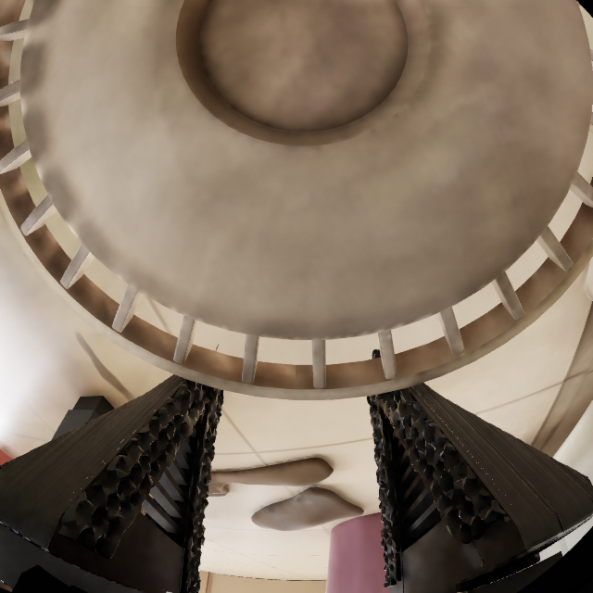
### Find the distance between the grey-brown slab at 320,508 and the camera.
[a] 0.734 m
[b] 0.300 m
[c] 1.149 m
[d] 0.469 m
[b]

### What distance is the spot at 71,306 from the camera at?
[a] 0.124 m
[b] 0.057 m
[b]

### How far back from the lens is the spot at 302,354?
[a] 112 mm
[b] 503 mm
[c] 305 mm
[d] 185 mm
[d]

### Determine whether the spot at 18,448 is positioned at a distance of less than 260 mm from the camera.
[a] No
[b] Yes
[a]

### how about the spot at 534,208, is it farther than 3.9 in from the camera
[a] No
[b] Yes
[a]

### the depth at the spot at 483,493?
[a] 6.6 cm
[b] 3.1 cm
[b]

